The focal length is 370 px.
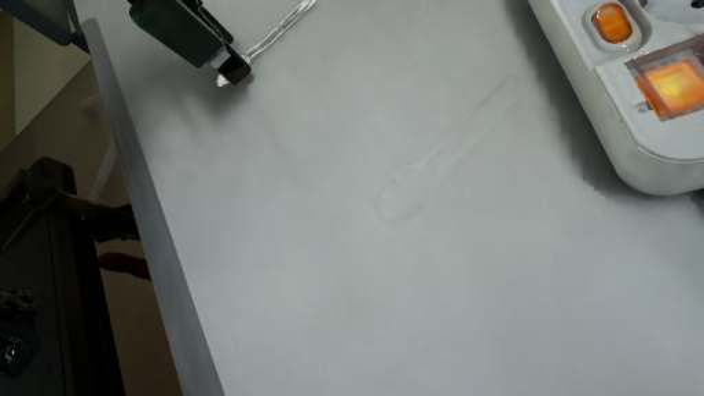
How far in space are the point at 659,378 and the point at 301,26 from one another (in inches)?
13.09

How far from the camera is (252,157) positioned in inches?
11.60

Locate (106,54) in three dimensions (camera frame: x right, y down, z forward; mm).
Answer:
(-326, -191, 491)

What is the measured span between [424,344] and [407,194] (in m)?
0.08

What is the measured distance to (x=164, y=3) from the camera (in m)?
0.22

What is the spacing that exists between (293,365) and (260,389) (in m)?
0.03

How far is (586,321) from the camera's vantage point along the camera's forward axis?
0.16 m

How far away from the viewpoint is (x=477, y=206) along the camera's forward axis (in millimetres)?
202

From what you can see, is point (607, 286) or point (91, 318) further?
point (91, 318)

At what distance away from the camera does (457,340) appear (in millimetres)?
182

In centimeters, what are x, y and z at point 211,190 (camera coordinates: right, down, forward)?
(-11.5, -0.6, 30.2)

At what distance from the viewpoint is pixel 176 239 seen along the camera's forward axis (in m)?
0.30

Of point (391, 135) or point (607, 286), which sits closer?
point (607, 286)

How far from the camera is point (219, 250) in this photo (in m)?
0.27

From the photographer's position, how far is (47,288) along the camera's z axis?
305 mm

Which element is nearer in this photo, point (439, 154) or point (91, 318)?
point (439, 154)

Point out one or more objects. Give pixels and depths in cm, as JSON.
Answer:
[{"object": "clear plastic spoon", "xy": [293, 17], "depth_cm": 33.6}]

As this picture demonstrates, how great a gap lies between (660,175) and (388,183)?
0.430ft
